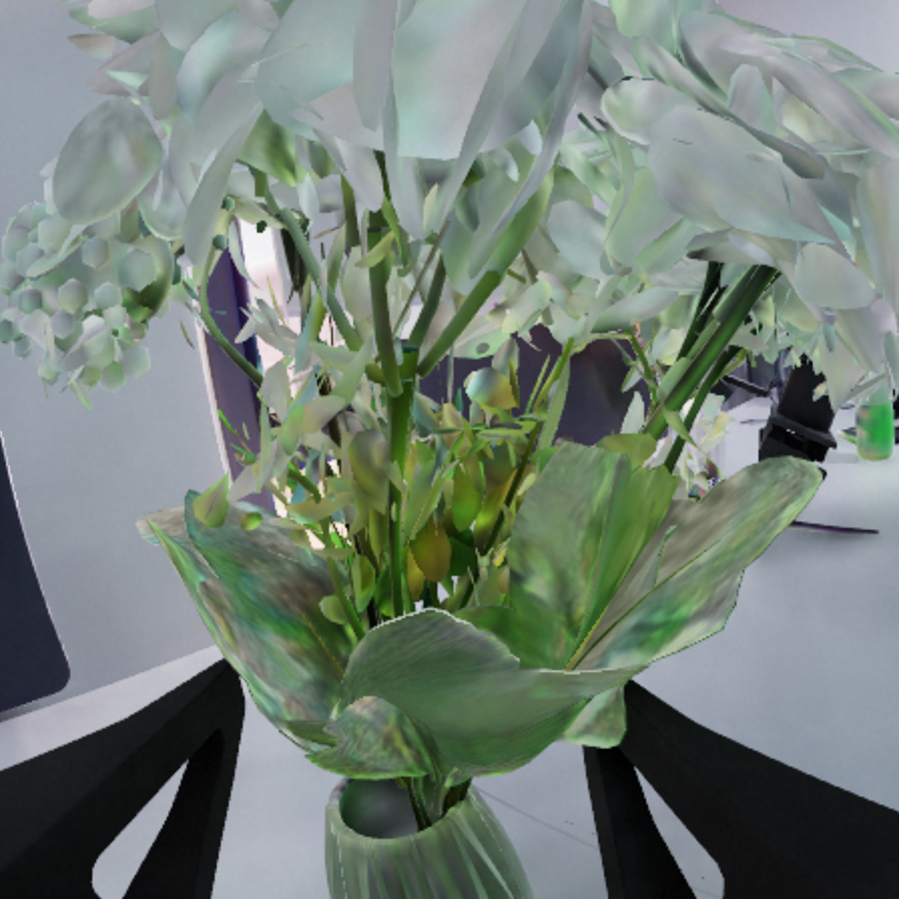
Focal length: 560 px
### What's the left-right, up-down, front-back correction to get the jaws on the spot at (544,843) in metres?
right: 0.052 / down: 0.165 / forward: 0.054

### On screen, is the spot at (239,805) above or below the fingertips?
below

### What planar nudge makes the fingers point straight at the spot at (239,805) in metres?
left: 0.113 / down: 0.201

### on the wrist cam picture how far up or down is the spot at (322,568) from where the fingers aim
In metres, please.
up: 0.018

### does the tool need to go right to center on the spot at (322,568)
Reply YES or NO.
NO

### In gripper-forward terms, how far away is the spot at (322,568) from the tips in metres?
0.017

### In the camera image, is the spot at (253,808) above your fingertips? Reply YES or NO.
NO

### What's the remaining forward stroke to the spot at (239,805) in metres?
0.098

